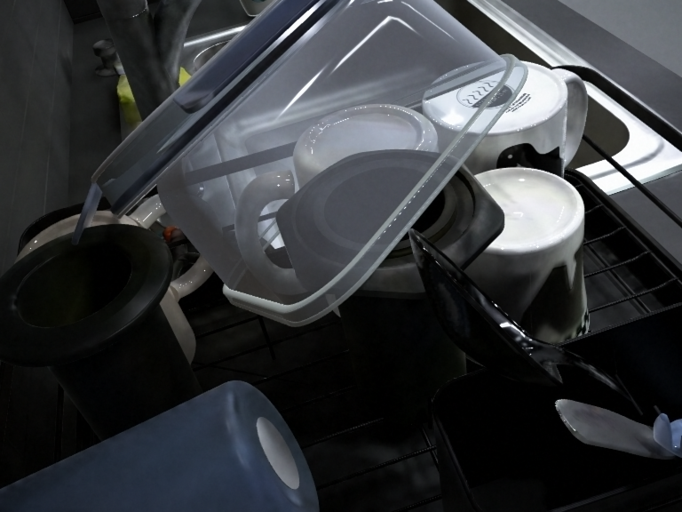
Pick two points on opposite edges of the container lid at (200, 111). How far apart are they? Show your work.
Real size: about 2.1 cm
Opposite edges: (179, 88), (215, 126)
Size in the image = sqrt((215 - 179)^2 + (126 - 88)^2) = 52 px
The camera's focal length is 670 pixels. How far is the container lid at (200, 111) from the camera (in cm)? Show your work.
Depth = focal length * real size / size in the image = 670 * 2.1 / 52 = 27.1 cm
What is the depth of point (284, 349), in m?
0.465
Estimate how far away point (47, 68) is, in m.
0.782
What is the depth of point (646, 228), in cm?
51.7
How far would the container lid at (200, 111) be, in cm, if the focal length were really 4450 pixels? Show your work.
Depth = focal length * real size / size in the image = 4450 * 2.1 / 52 = 179.7 cm
